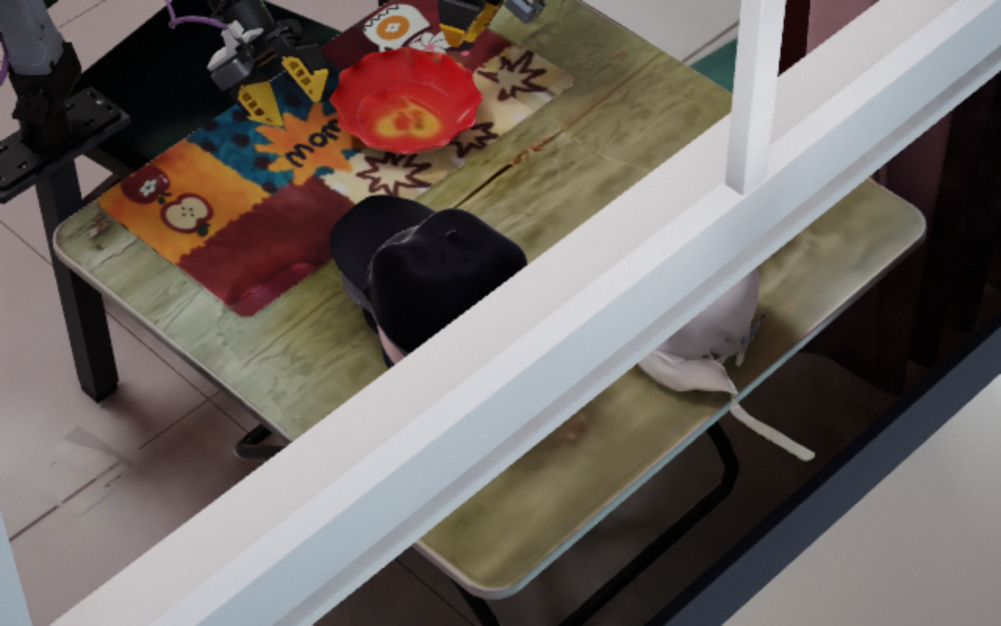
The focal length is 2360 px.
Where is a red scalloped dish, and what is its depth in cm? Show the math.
Pixel: (383, 100)
Endpoints: (336, 89), (475, 112)
Size in pixels = √((475 − 336)² + (112 − 89)²) = 141 px
True size ≈ 18.7 cm
Depth = focal length × true size / size in pixels = 2360 × 18.7 / 141 = 313.0 cm
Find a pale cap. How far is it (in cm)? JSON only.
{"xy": [670, 363], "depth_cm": 279.5}
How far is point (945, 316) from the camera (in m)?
3.334
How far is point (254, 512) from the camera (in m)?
2.118
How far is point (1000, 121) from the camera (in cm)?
316.4
